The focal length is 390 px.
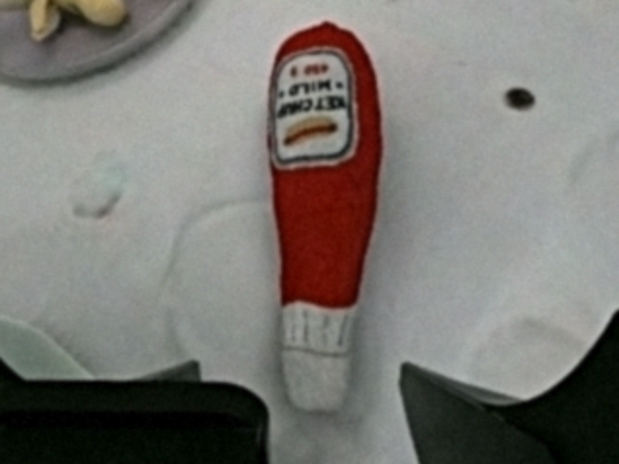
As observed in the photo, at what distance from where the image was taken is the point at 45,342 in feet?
0.815

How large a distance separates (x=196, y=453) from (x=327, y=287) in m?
0.181

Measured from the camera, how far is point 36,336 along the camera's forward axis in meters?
0.246

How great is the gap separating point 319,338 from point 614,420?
167 mm

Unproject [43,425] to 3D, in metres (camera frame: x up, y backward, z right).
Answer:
(-0.016, -0.041, -0.024)

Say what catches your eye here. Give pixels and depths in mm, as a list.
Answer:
- red plush ketchup bottle (329, 229): 216 mm
- peeled toy banana (96, 2): 311 mm

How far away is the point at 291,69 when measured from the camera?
22.5 centimetres

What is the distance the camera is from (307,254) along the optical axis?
219 mm

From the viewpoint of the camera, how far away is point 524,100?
26.7cm

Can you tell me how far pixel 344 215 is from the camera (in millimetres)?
217

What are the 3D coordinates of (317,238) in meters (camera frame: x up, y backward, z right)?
(0.003, -0.217, 0.005)

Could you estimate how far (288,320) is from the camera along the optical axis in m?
0.226

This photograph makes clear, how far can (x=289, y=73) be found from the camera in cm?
22.5

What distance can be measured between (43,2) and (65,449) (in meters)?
0.405
